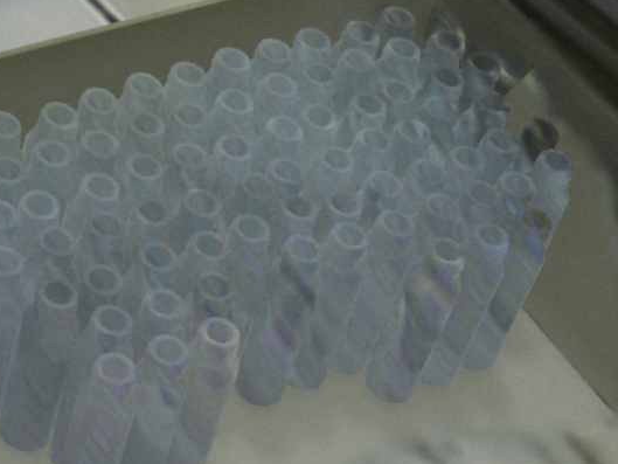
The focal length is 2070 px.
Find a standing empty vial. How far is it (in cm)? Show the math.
Pixel: (435, 286)
Opposite edges: (391, 308), (442, 330)
Size in the image = sqrt((442 - 391)**2 + (330 - 308)**2) = 56 px
True size ~ 1.7 cm
Depth = focal length * true size / size in the image = 2070 * 1.7 / 56 = 62.8 cm
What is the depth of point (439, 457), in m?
0.630
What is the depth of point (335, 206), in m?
0.604
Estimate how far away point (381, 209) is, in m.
0.606
